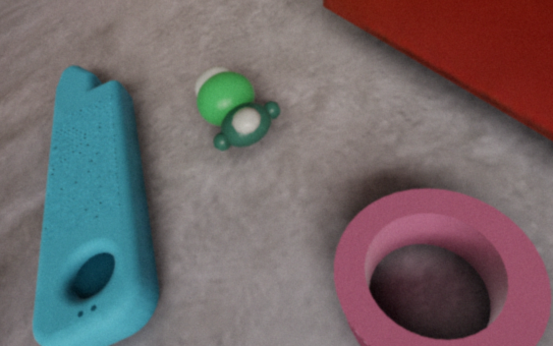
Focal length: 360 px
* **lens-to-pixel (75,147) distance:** 14.4 cm
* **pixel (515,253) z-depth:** 7.5 cm
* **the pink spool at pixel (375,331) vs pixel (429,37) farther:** pixel (429,37)
